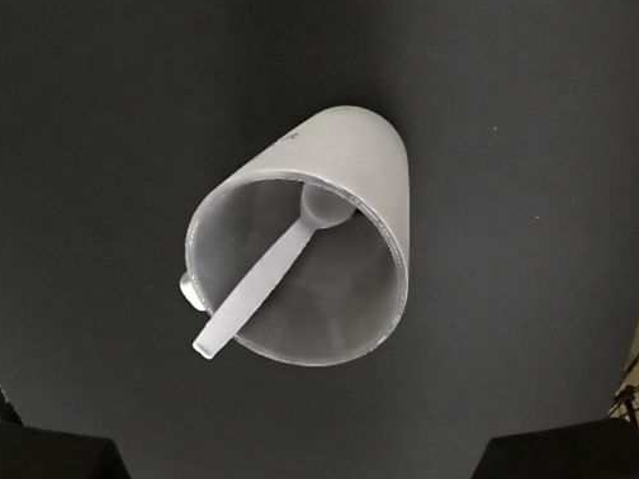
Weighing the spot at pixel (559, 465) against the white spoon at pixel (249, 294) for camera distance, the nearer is the spot at pixel (559, 465).
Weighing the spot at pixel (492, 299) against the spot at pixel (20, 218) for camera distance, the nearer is the spot at pixel (492, 299).
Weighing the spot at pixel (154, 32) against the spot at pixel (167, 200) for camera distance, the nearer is the spot at pixel (154, 32).
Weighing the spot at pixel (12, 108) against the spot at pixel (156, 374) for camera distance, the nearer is the spot at pixel (12, 108).
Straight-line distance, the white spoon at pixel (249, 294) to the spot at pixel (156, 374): twenty-seven centimetres.
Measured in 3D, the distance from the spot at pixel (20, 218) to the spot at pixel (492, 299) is thirty-nine centimetres.
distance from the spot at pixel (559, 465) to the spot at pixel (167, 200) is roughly thirty-two centimetres
